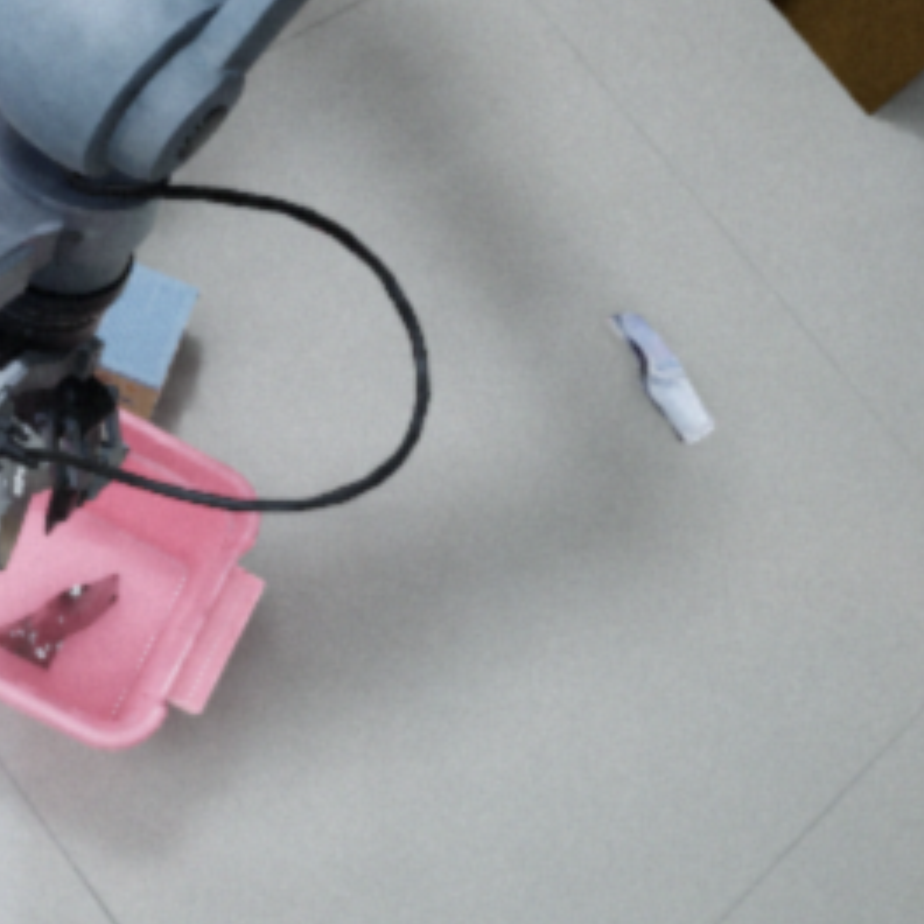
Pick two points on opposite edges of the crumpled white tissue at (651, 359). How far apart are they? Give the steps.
True span ≈ 11.8 cm
Opposite edges: (626, 315), (696, 437)
Span in pixels = √((696 - 626)² + (437 - 315)²) = 141 px
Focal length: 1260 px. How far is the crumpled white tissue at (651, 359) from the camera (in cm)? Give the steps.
Depth = focal length × true span / span in pixels = 1260 × 11.8 / 141 = 105.4 cm
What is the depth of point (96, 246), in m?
0.508
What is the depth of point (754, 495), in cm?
105.9
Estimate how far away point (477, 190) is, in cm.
108.4
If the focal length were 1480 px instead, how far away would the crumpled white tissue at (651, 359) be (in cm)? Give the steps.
Depth = focal length × true span / span in pixels = 1480 × 11.8 / 141 = 123.9 cm
